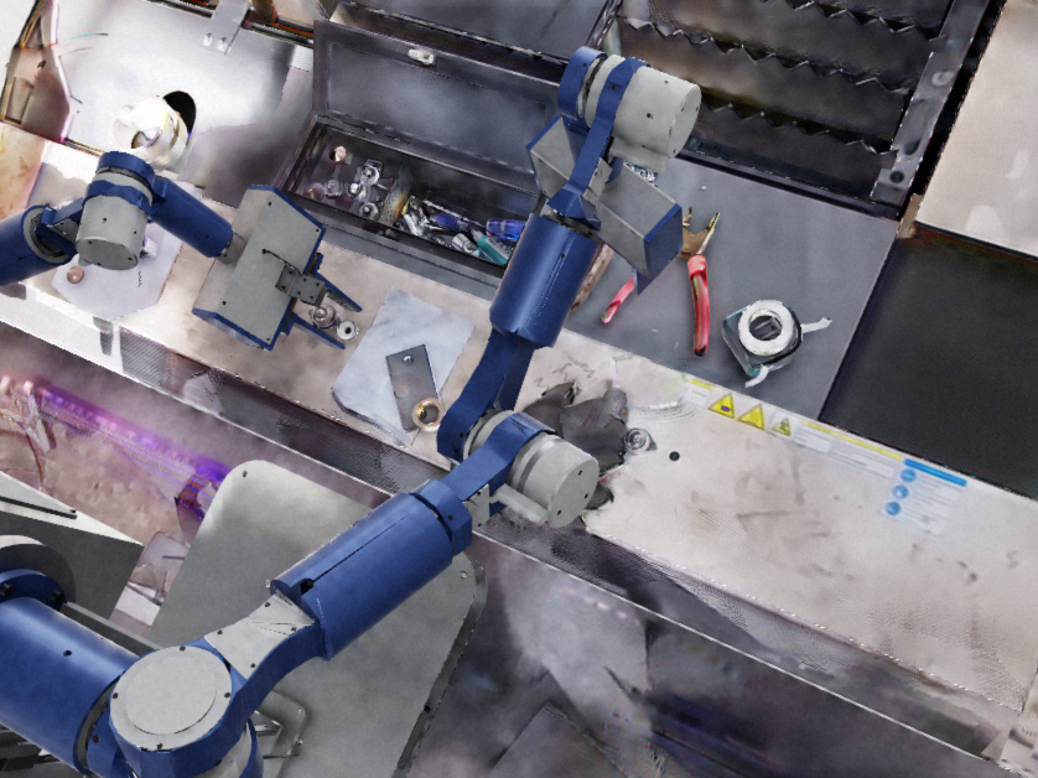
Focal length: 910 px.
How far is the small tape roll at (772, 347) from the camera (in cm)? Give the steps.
True span: about 5.9 cm
Edge pixels: (765, 301), (765, 355)
Span in the image = 355 - 301 = 54 px
Depth = focal length * true span / span in the image = 910 * 5.9 / 54 = 99.4 cm
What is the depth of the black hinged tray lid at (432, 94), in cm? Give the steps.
True span: about 13.5 cm
Edge pixels: (416, 155), (444, 52)
Span in the image = sqrt((444 - 416)^2 + (155 - 52)^2) = 107 px
Depth = focal length * true span / span in the image = 910 * 13.5 / 107 = 114.8 cm
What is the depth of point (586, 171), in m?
0.685
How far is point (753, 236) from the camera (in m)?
1.067
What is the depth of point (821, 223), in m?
1.052
